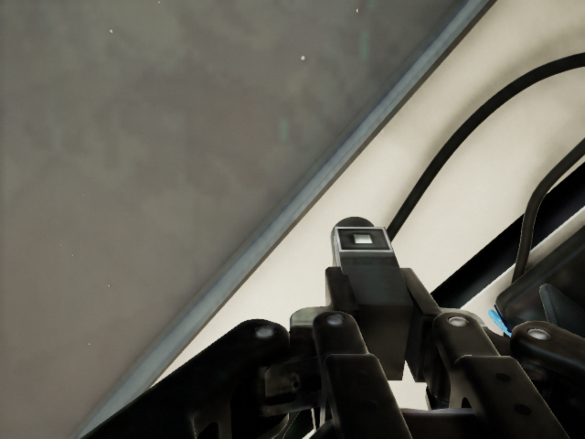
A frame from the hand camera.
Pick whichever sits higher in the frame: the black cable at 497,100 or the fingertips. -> The black cable at 497,100.
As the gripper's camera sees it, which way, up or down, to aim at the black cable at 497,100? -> Up.
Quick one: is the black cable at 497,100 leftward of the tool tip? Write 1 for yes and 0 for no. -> 0
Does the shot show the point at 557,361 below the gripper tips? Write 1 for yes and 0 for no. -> 1.
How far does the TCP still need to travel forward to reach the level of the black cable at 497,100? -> 73 millimeters.
